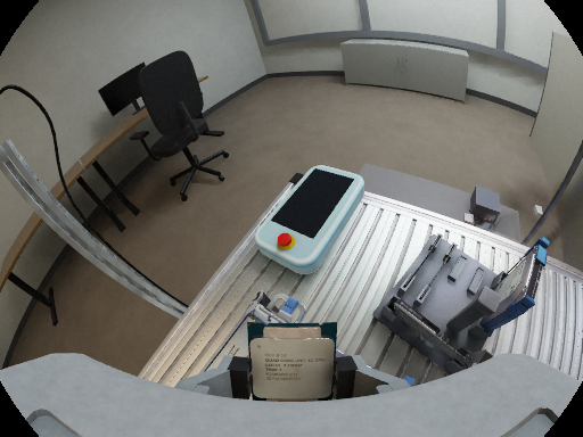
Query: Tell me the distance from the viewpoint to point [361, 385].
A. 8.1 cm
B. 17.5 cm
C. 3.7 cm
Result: A
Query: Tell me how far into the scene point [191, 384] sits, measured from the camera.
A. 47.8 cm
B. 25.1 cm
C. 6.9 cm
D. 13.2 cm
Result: C
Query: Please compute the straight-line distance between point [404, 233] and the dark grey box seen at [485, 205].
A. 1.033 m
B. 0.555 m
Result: B
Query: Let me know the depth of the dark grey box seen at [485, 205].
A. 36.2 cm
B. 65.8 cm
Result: B
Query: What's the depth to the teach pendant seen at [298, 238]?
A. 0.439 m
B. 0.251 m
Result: A
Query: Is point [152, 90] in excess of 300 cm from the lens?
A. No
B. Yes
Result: A
